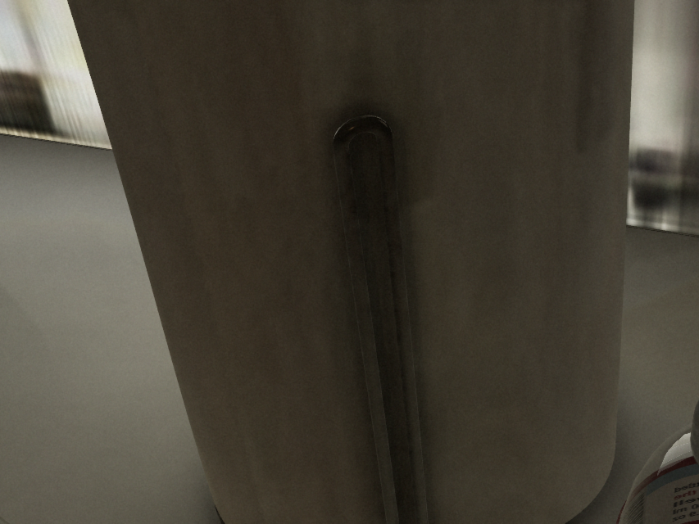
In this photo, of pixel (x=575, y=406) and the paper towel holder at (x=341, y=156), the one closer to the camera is the paper towel holder at (x=341, y=156).
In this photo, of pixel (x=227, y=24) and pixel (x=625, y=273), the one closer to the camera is pixel (x=227, y=24).
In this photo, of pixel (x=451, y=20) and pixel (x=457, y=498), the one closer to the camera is pixel (x=451, y=20).
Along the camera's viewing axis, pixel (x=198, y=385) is 47.0 centimetres out.
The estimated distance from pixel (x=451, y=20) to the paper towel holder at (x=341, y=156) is 4.4 centimetres.
